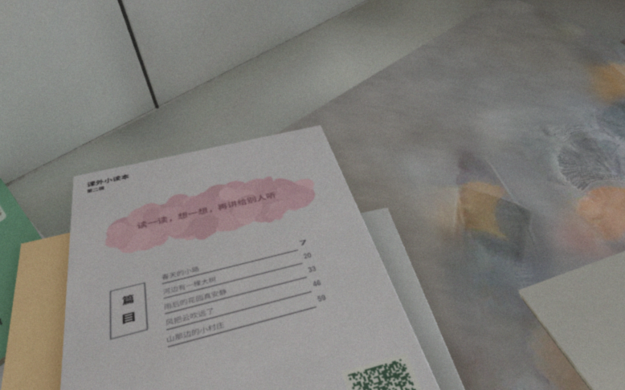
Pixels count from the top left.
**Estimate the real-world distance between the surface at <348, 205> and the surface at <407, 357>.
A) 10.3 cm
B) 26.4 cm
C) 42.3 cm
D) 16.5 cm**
A) 10.3 cm

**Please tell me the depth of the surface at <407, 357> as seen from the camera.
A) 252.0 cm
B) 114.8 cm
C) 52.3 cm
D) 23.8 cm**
D) 23.8 cm

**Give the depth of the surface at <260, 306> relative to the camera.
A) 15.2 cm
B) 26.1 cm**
B) 26.1 cm

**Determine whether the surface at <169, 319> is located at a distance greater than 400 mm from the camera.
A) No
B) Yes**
A) No

